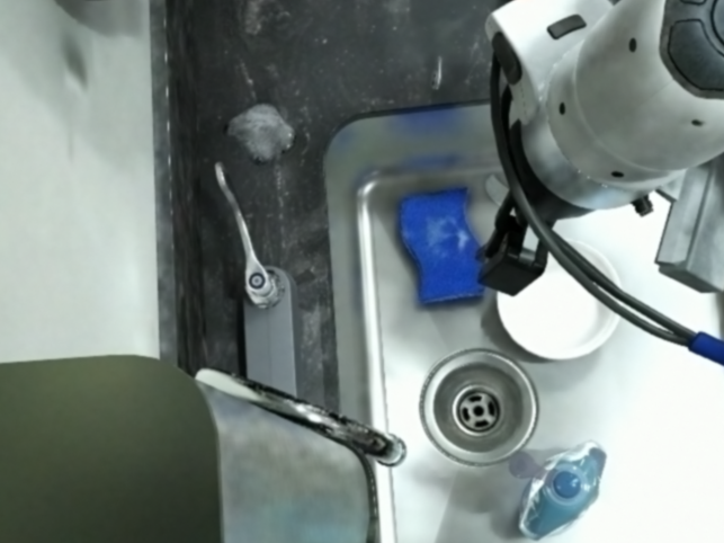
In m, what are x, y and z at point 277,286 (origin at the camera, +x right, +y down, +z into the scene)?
(-0.074, 0.013, 0.987)

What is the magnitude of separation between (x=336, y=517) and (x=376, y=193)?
0.693m

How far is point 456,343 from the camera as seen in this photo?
1149 millimetres

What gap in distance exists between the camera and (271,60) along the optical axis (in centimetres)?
107.4

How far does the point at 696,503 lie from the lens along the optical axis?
1088 mm

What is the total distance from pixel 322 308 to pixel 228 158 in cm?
17.2

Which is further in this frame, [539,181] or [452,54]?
[452,54]

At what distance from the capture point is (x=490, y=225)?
3.828 ft

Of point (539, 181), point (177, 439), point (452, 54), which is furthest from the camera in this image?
point (452, 54)

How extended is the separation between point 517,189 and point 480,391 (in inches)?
22.19

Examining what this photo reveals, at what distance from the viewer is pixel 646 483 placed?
1.098 m

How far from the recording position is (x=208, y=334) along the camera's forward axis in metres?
1.025

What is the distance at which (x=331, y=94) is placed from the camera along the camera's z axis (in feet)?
3.477

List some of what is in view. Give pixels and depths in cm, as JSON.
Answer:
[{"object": "blue kitchen sponge", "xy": [447, 257], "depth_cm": 114.5}, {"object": "tap handle", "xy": [253, 268], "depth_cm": 96.6}]

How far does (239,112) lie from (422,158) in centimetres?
21.3

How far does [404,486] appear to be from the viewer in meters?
1.121

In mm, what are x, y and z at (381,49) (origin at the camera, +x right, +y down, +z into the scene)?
(18, -210, 1064)

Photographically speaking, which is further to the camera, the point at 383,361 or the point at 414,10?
the point at 383,361
